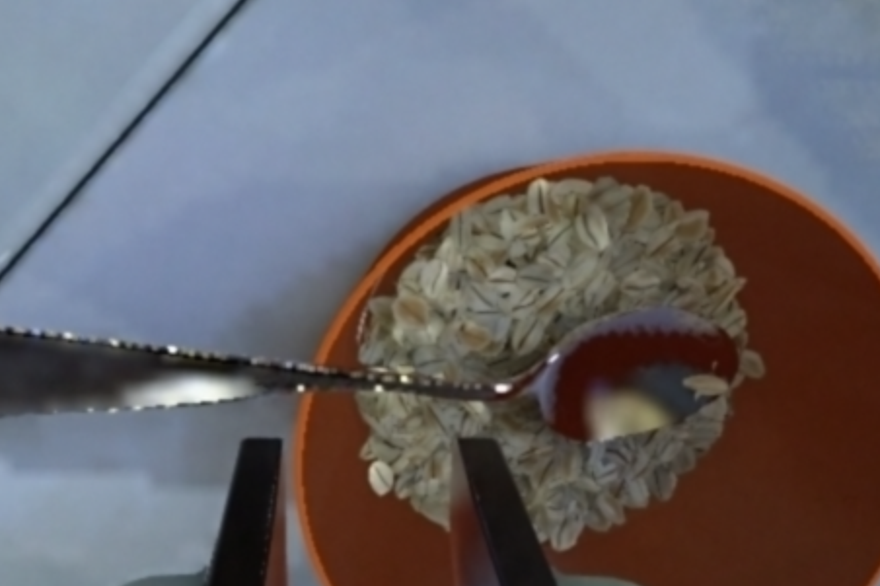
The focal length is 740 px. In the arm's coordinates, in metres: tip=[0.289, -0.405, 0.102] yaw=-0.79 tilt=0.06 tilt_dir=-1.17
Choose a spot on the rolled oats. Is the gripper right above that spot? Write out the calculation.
Rolled oats: at (442, 277)
Going straight down, the gripper lands at: (345, 329)
Gap right in the picture ~ 0.020 m
Gap up in the picture ~ 0.018 m
Picture right, in the arm's axes = (cos(yaw), sin(yaw)) = (cos(-0.79), sin(-0.79)) = (0.704, -0.710)
Picture up, in the arm's axes = (-sin(yaw), cos(yaw)) = (0.710, 0.704)
Move = gap right * picture right + gap up * picture up = 0.020 * (0.704, -0.710) + 0.018 * (0.710, 0.704) = (0.027, -0.002) m
Target = tip + move = (0.289, -0.405) + (0.027, -0.002) = (0.316, -0.407) m
Length of the move = sqrt(0.027**2 + (-0.002)**2) = 0.027 m
Lined up (within 0.02 m)? 0.027 >= 0.02, so no
